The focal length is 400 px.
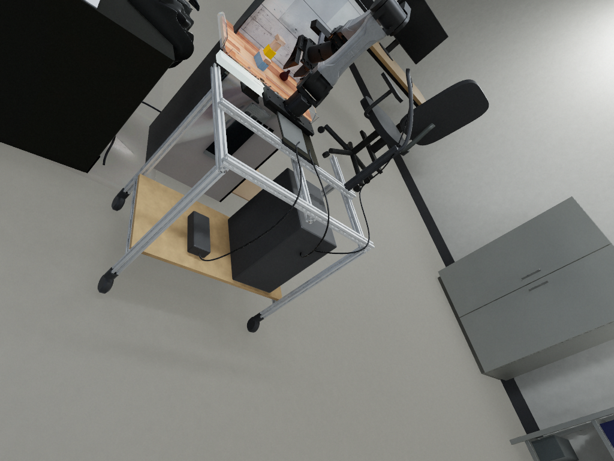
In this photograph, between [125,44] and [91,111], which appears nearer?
[125,44]

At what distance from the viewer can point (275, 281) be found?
1.266 m

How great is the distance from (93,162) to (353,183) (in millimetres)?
810

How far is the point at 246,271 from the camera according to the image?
3.914 feet

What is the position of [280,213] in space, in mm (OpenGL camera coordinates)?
(-77, 49, -1170)

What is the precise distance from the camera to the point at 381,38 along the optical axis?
3.482 ft

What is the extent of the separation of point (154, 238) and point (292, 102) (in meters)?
0.541

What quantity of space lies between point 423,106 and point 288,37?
1.465 meters

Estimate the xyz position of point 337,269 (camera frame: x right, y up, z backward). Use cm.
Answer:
(9.4, -12.0, -123.0)

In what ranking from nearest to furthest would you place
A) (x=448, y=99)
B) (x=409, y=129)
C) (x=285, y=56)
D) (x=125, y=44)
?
(x=125, y=44) → (x=409, y=129) → (x=285, y=56) → (x=448, y=99)

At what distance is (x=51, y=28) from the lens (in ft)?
2.948

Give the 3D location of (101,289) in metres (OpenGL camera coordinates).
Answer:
(-0.538, -0.155, -1.041)

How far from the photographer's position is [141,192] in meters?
1.139

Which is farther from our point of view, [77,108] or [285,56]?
[285,56]

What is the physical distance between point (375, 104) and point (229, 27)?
165.7 centimetres

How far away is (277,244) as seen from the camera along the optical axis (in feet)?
3.702

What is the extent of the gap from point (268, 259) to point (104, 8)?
74.0 centimetres

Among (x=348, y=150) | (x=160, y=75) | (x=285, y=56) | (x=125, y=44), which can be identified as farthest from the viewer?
(x=348, y=150)

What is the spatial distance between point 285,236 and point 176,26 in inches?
25.12

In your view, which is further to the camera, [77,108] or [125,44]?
[77,108]

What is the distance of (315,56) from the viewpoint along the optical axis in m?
1.357

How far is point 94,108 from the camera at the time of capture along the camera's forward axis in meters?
1.084

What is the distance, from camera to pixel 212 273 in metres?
1.172
